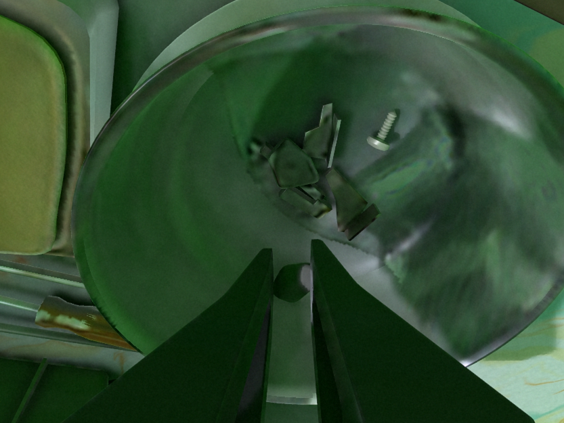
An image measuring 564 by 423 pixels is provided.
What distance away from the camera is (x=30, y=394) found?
0.631 feet

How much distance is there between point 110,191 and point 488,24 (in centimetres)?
11.5

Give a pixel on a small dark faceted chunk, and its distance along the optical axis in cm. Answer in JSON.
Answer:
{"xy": [292, 281], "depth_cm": 11.8}

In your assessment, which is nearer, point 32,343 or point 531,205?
point 531,205

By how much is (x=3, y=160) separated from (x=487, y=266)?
14.2 cm

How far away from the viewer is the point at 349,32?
0.359ft

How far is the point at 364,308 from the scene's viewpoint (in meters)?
0.07

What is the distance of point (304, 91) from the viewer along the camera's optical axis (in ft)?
0.41

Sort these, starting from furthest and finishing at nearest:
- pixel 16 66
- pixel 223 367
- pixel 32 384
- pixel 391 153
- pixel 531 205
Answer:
pixel 32 384
pixel 391 153
pixel 531 205
pixel 16 66
pixel 223 367

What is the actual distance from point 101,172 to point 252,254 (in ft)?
0.28

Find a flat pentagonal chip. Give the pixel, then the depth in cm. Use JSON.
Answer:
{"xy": [299, 173], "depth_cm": 13.4}

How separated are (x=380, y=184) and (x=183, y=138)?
71mm

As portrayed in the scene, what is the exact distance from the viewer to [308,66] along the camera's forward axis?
120 mm

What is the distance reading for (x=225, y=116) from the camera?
0.13 meters

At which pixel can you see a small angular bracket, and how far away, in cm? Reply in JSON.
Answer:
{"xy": [348, 198], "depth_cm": 14.5}

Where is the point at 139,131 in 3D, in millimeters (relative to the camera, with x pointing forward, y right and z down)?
(107, -38, -21)

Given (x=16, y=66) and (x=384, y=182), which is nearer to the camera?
(x=16, y=66)

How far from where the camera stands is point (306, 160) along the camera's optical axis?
13.3cm

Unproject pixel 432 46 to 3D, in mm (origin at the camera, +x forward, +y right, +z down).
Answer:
(105, 40, -44)

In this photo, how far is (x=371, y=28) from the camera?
10.6 centimetres
